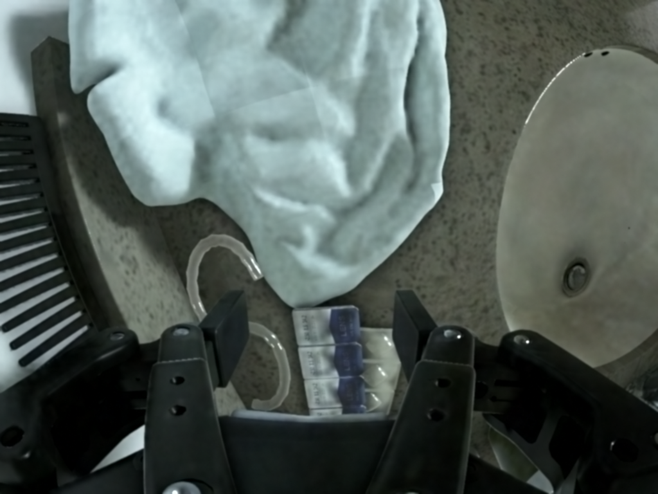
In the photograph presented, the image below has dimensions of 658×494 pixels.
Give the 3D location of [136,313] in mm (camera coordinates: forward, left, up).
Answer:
(161, 109, -38)

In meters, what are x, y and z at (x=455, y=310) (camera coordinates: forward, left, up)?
(0.234, -0.097, -0.048)

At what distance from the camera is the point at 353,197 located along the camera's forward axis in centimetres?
19.0

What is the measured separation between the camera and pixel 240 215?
0.199 meters

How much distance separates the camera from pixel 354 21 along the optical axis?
14.0 centimetres

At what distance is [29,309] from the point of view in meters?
0.099

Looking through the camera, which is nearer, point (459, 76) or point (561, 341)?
point (459, 76)

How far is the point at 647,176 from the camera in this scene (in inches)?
12.49

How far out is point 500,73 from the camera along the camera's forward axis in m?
0.194

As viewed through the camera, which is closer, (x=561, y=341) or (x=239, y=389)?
(x=239, y=389)

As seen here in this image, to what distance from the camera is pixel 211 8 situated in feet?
0.436

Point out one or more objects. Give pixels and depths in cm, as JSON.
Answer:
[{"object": "black comb", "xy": [47, 180], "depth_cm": 12.5}, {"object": "clear retainer", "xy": [286, 376], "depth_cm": 23.6}]

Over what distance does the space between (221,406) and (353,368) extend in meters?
0.103

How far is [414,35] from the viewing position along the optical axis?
0.496 ft

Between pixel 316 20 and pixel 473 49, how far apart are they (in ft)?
0.401

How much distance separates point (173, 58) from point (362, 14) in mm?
102

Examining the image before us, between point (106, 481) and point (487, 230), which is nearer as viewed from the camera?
point (106, 481)

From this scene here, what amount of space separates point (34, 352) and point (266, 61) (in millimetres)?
179
